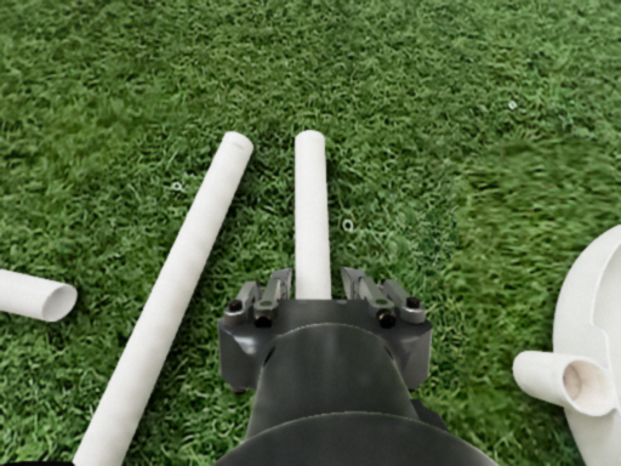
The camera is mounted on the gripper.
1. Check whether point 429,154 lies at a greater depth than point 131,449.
yes
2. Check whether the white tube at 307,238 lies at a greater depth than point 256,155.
no
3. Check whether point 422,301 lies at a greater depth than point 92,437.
yes
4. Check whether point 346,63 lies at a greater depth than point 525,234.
yes
